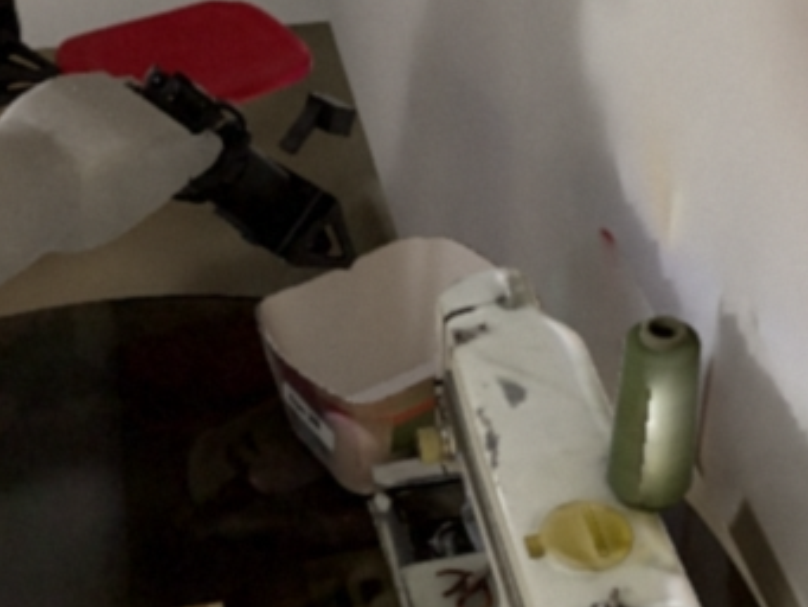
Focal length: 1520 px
The green thread spool sits 0.85 metres from the camera.
Edge to edge, the green thread spool spans 0.05 metres.
